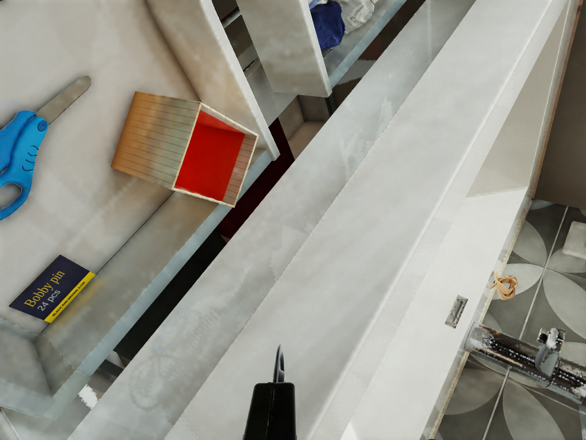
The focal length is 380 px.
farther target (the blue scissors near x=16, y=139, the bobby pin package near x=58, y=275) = the bobby pin package
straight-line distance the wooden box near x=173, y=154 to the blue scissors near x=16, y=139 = 10.7 cm
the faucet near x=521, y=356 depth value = 54.5 cm
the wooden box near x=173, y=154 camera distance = 28.9 cm
